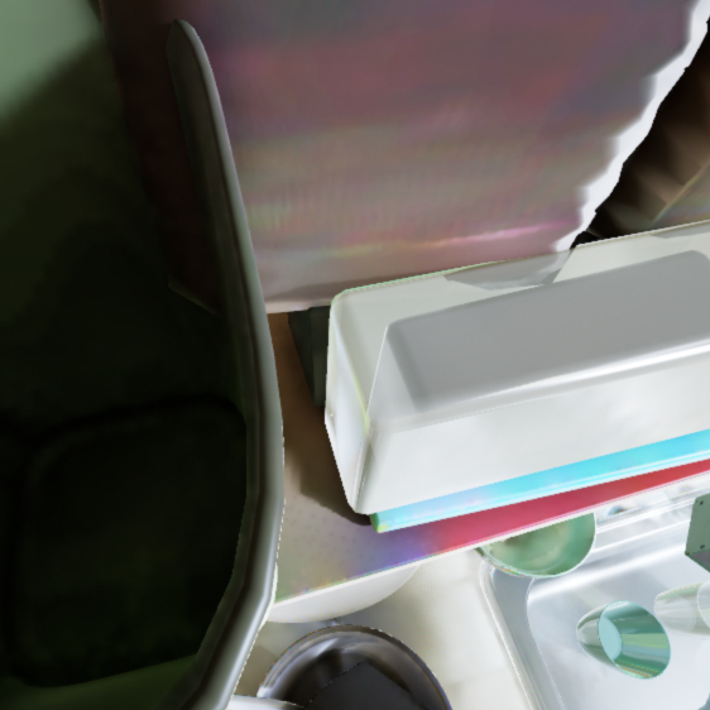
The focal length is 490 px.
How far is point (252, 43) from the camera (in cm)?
7.5
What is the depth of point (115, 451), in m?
0.184
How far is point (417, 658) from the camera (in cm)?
51.1
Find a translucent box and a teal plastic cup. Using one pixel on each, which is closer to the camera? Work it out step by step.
Translucent box: at (672, 368), depth ≈ 10.9 cm
Teal plastic cup: at (628, 624), depth ≈ 66.8 cm
Compare the depths: 10.9 < 66.8
Closer: translucent box
